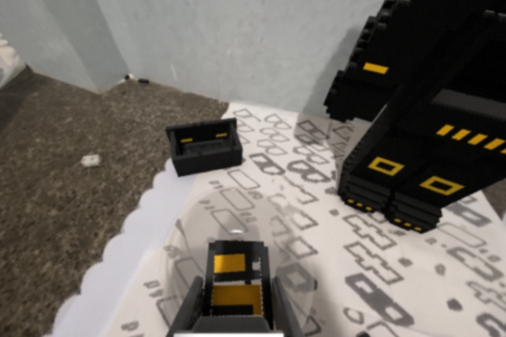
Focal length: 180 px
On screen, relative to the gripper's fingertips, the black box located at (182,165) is higher.
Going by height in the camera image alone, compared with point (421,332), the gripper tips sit higher.
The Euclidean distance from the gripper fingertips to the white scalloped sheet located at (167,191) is 7.4 in.
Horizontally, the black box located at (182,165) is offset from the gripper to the left.
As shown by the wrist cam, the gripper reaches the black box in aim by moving up.
